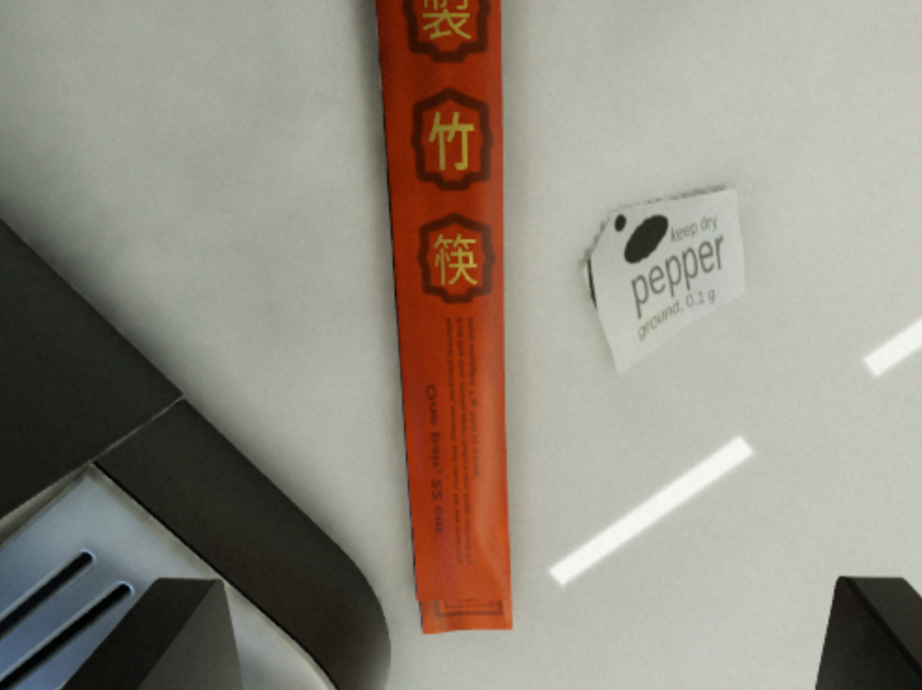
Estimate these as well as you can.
gripper aperture needed for the pepper packet at pixel <694, 262>? Tell me briefly. The pepper packet at pixel <694, 262> is roughly 39 millimetres across.
Looking at this photo, what's the depth of the drip tray at pixel <161, 481>? Tell me briefly. Looking through the camera, the drip tray at pixel <161, 481> is about 140 millimetres away.
